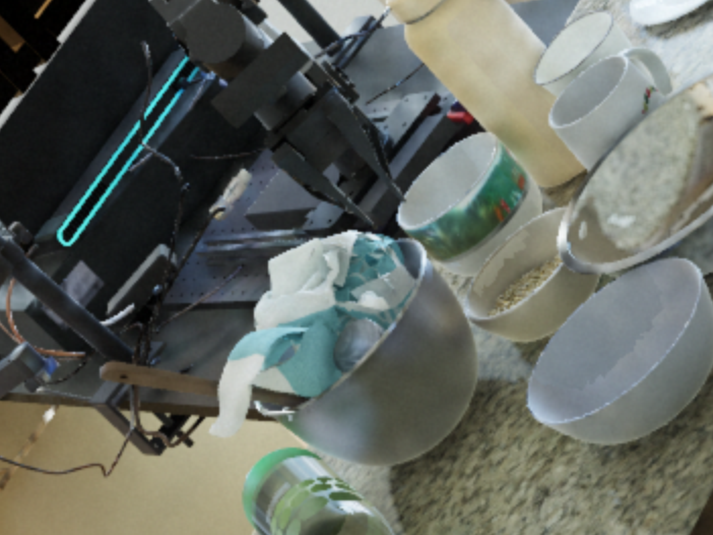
Q1. Where along the depth axis is the white bowl located at [620, 346], counting from the camera?
[A] 3.78 meters [B] 2.15 meters
A1. B

Q2. Roughly how far is the white mug located at [620, 100] from the white bowl located at [620, 346] in the actual scene?
[A] 0.26 meters [B] 0.13 meters
A2. A

Q3. Work out how far the green lidded clear bottle located at [307, 525] is from the camera's viewpoint.
[A] 2.18 meters [B] 12.00 meters [C] 6.79 meters [D] 3.84 meters
A3. A

Q4. Estimate the camera's range to the white mug located at [620, 100].
[A] 2.31 meters [B] 1.26 meters
A4. A

Q5. Let me check the distance from the green lidded clear bottle located at [307, 525] to the steel bowl located at [683, 149].
[A] 0.32 meters [B] 0.46 meters
A5. B

Q6. How far apart are the spot at pixel [523, 137] and the grey pot located at [382, 393] in real space, point to point?
[A] 0.36 meters [B] 0.23 meters
A6. A

